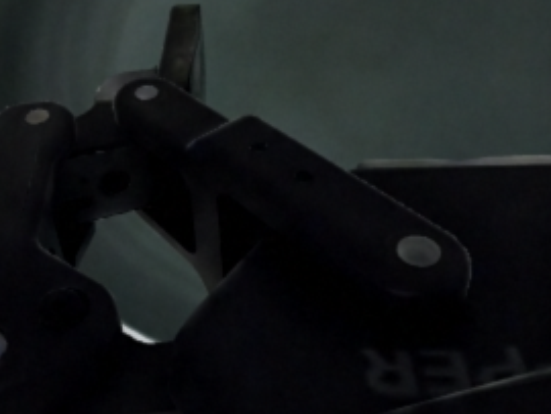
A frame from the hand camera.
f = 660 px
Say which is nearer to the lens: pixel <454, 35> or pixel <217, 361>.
pixel <217, 361>
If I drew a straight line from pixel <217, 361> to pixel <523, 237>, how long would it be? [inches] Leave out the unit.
1.7
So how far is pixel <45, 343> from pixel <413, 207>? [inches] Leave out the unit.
2.0
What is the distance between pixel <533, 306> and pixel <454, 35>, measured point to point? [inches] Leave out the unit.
6.3
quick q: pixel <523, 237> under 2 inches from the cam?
No
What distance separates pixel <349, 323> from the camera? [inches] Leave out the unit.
3.1
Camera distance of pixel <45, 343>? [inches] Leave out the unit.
2.9
